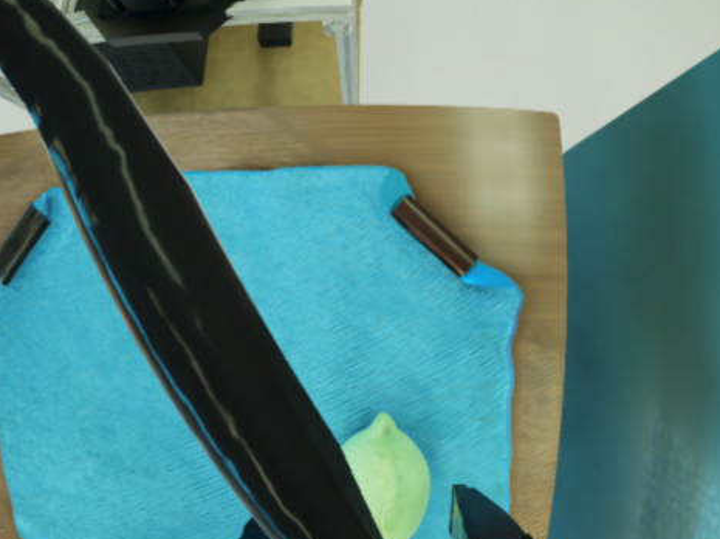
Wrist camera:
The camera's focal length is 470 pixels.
Let me know the depth of the spot at (64, 532). Roughly is fine.
21 centimeters
Estimate depth: the spot at (536, 274). Roughly is fine.
22 centimeters
depth from camera for the spot at (493, 384)
Roughly is fine.
21 centimeters
